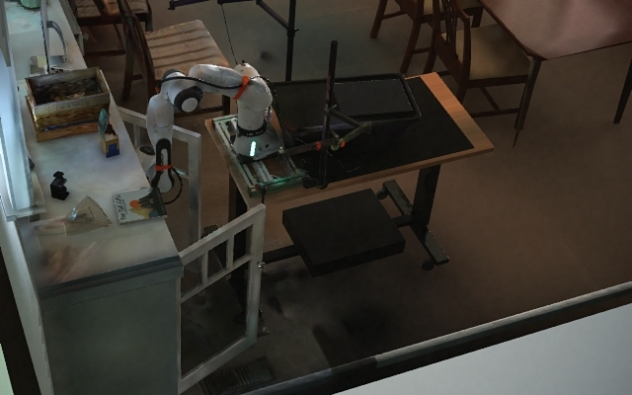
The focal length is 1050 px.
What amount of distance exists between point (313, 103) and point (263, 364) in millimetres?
1238

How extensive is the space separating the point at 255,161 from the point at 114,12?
1978 mm

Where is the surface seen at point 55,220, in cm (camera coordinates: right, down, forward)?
(-97.6, 8.7, 393.6)

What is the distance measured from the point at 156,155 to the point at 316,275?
119.6cm

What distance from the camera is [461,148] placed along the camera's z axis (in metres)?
4.802

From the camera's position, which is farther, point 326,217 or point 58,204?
point 326,217

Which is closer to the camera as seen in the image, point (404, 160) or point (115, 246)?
point (115, 246)

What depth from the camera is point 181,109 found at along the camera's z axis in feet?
13.638

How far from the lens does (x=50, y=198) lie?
4.016 metres

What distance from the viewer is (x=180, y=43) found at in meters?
5.857

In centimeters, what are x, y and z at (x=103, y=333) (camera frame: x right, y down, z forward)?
(-79.3, 50.6, 390.6)

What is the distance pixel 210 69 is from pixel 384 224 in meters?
1.478

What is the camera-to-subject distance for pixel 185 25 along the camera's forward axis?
600.6 cm

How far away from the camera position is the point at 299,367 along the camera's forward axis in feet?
15.973

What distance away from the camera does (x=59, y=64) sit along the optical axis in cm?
494.4

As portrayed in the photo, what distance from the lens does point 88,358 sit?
13.038ft

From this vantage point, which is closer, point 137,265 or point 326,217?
point 137,265
